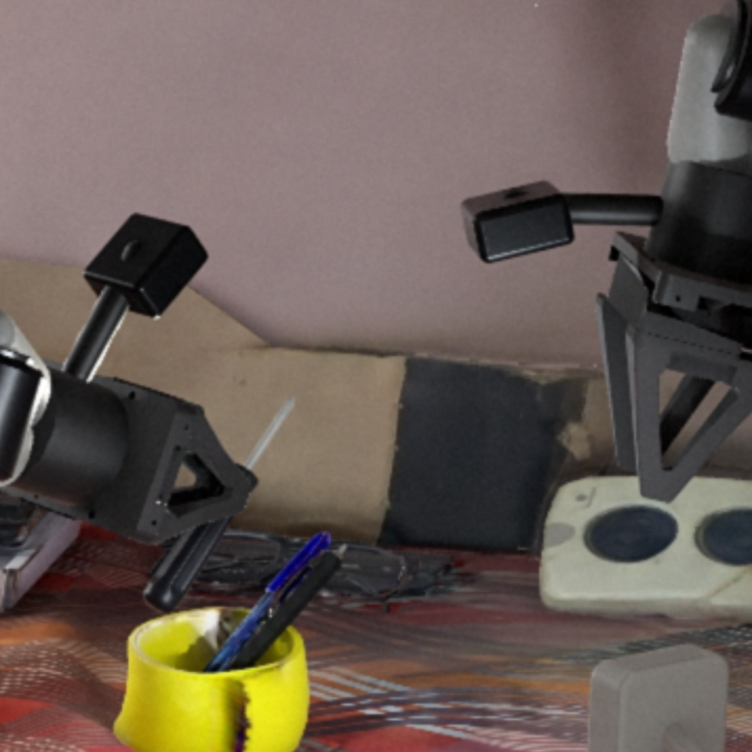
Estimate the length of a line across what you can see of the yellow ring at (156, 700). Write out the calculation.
Physical size ≈ 8.7 cm
Edges: (126, 687), (309, 687)
Apparent size = 309 - 126 = 183 px
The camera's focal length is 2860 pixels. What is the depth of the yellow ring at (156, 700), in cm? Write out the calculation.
Depth = focal length × physical size / apparent size = 2860 × 8.7 / 183 = 136.0 cm
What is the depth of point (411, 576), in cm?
160.6
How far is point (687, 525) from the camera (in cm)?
161.4
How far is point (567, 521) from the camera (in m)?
1.624
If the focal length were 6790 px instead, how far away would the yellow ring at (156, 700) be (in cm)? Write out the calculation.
Depth = focal length × physical size / apparent size = 6790 × 8.7 / 183 = 322.8 cm
